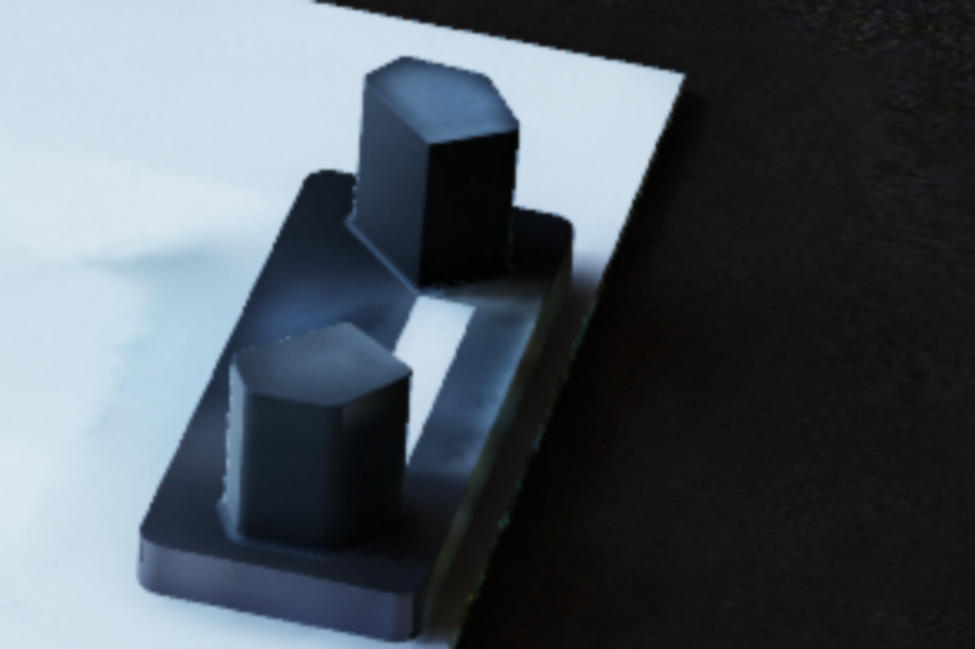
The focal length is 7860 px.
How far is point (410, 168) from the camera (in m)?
1.606
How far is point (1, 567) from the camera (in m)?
1.555
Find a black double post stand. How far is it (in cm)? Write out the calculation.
Location: (307, 480)
Endpoints: (244, 302), (512, 415)
Size in the image = √((512 − 244)² + (415 − 302)²) = 291 px
Physical size ≈ 6.2 cm
Depth = focal length × physical size / size in the image = 7860 × 6.2 / 291 = 167.5 cm
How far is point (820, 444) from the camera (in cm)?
162.2
